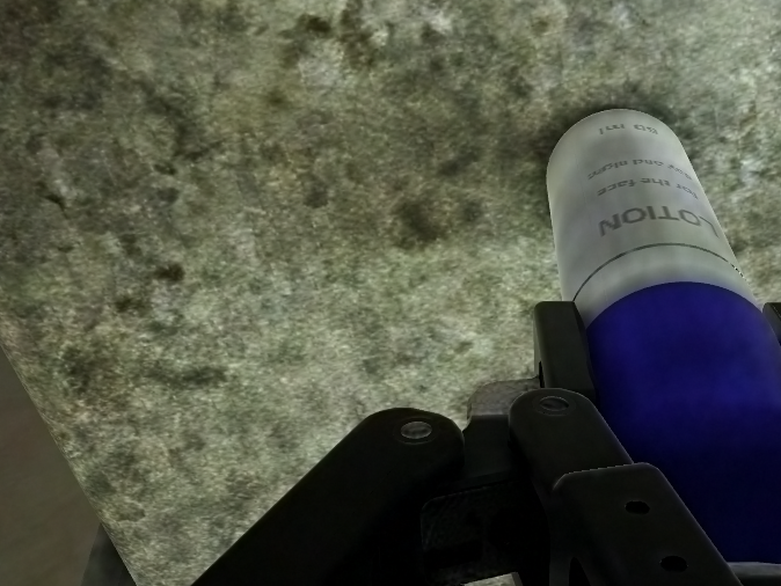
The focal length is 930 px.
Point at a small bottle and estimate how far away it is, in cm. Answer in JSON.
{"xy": [633, 206], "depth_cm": 17.9}
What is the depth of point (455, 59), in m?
0.22
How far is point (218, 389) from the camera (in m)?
0.27
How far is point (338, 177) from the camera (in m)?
0.23
